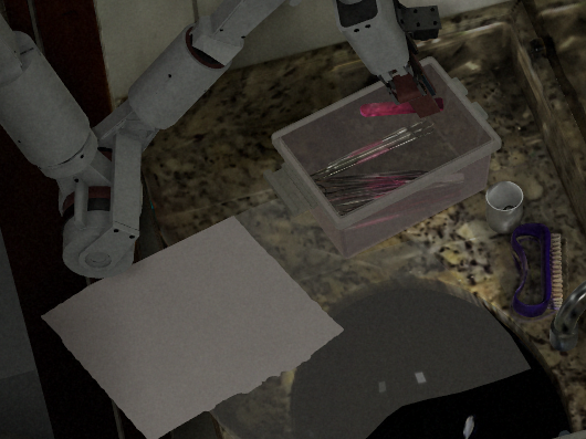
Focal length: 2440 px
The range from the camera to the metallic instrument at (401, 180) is 2.48 m.
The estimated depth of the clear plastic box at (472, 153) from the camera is 2.40 m.
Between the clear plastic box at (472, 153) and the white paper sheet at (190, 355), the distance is 0.34 m.
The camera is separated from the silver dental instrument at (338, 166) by 2.49 m.
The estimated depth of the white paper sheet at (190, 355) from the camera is 2.38 m.
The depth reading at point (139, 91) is 2.22 m.
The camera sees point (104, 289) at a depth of 2.43 m.
